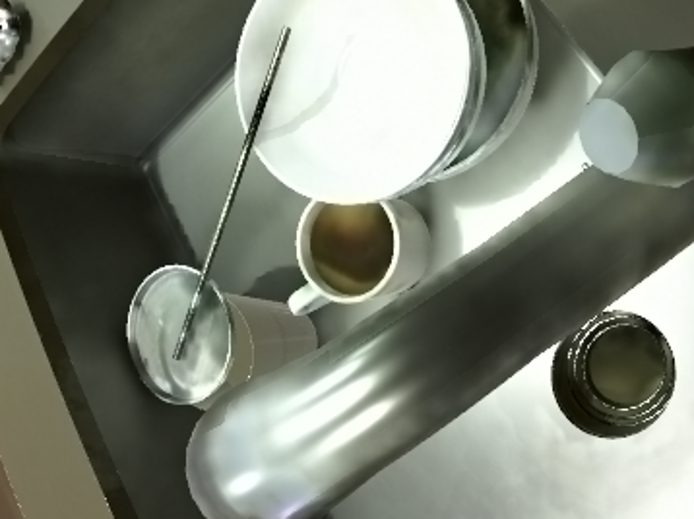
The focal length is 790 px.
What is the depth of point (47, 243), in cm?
59.7
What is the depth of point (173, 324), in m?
0.556
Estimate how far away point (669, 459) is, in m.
0.426
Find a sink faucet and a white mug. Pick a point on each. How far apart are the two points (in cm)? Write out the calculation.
Sink faucet: at (270, 436), depth: about 17.2 cm
White mug: at (330, 252), depth: about 54.1 cm
Offset in the image plane: about 5.3 cm
Depth offset = 54.1 - 17.2 = 36.9 cm
Total distance = sqrt(offset in the image plane^2 + depth offset^2) = sqrt(5.3^2 + 36.9^2) = 37.3 cm
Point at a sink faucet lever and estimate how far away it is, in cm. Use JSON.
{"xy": [667, 140], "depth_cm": 9.6}
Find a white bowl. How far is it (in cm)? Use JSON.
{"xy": [396, 90], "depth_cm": 50.4}
